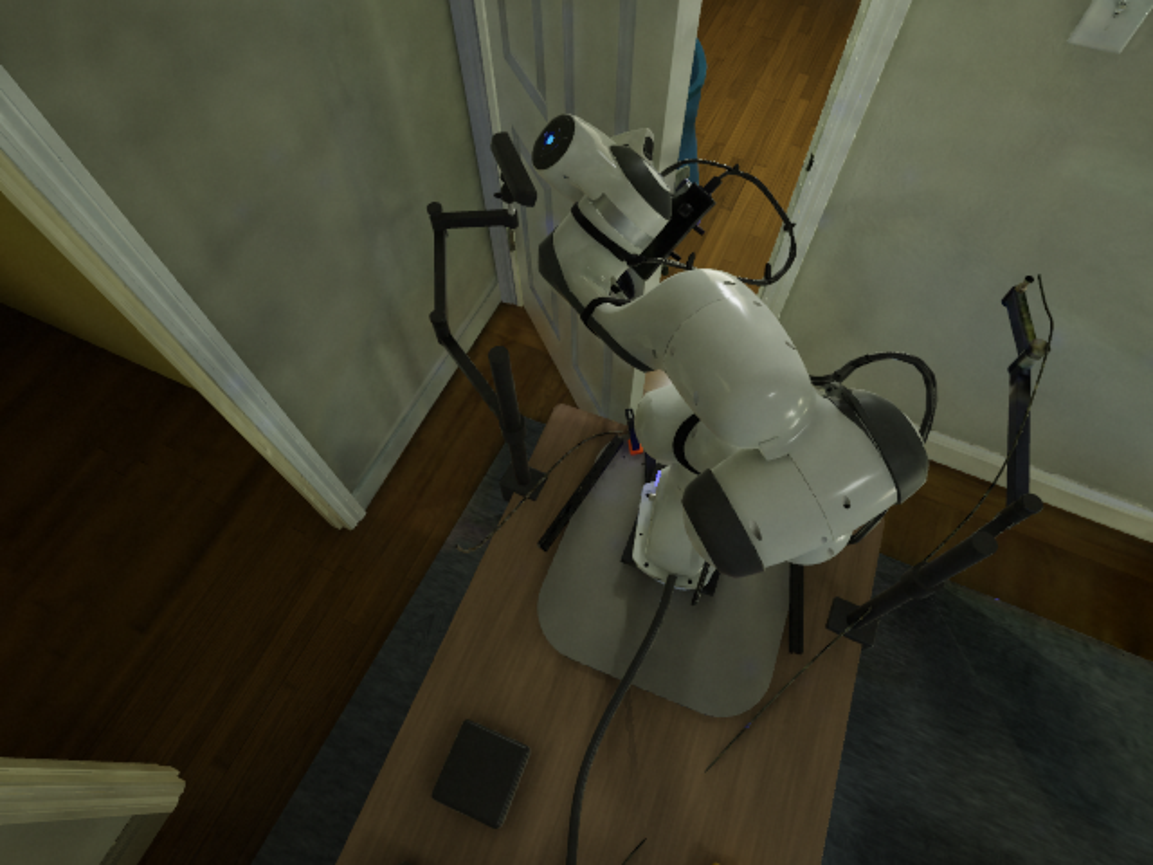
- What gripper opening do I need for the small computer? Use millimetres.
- 116mm
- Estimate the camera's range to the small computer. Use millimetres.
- 997mm
